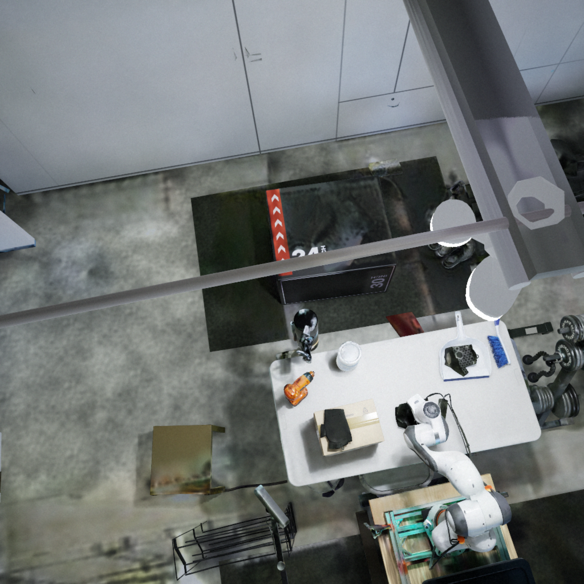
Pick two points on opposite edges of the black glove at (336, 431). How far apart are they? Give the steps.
Actual size: about 16.8 cm
Endpoints: (336, 409), (336, 448)
Size in pixels = 448 - 409 = 39 px
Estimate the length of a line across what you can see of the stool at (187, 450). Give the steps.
Actual size: about 38.4 cm
Endpoints: (187, 425), (187, 493)
Size in pixels = 493 - 425 = 68 px
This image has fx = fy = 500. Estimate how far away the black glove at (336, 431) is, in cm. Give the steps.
Depth = focal length * actual size / size in pixels = 500 * 16.8 / 39 = 215.4 cm
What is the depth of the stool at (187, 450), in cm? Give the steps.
Depth = focal length * actual size / size in pixels = 500 * 38.4 / 68 = 282.4 cm
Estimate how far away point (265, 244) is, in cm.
368.8
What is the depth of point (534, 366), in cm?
333.2
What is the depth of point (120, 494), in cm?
315.8
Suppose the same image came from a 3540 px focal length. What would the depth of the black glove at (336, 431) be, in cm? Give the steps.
Depth = focal length * actual size / size in pixels = 3540 * 16.8 / 39 = 1524.9 cm
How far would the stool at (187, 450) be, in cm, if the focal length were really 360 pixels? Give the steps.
Depth = focal length * actual size / size in pixels = 360 * 38.4 / 68 = 203.3 cm
